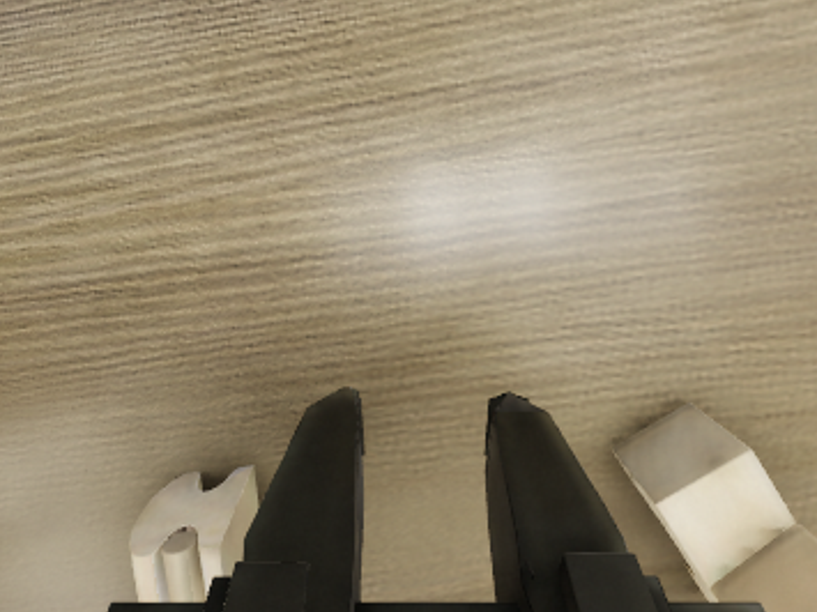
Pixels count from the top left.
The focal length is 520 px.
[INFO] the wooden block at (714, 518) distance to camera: 14.0 centimetres.
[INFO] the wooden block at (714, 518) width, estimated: 3.0 centimetres.
